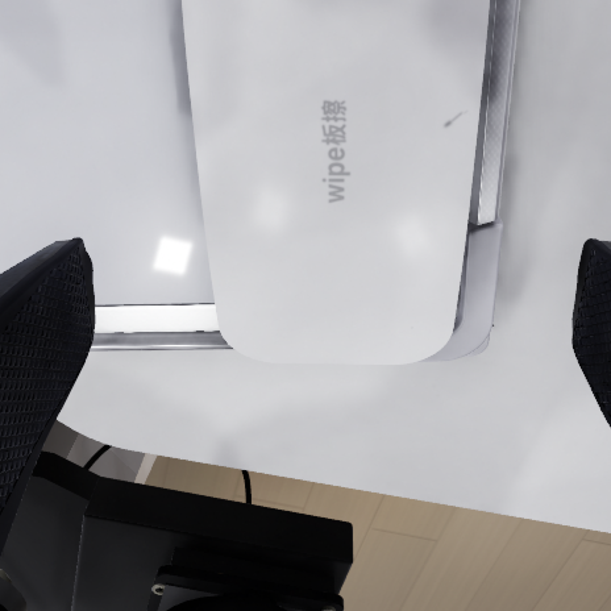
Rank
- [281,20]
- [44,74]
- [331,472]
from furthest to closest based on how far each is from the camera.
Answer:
[331,472], [44,74], [281,20]

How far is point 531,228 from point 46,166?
14.2 centimetres

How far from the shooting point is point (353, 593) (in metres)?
1.739

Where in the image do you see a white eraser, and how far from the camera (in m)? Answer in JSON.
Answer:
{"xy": [358, 87], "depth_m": 0.110}

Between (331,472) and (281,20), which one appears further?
(331,472)

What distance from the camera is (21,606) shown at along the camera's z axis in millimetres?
52

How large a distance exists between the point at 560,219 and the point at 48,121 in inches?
5.88

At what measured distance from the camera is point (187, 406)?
0.762 ft

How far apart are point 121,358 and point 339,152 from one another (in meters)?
0.132

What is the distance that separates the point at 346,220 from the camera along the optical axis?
5.08 inches

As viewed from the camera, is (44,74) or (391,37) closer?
(391,37)

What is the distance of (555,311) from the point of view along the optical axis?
198 mm

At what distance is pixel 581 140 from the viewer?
0.160 metres

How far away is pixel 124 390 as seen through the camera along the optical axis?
22.9 centimetres

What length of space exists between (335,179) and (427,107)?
0.024 m

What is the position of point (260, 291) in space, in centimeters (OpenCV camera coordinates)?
(-1.0, -0.5, 14.6)

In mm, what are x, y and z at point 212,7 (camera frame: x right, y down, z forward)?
(-18, -58, 105)

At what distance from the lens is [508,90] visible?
13.5cm
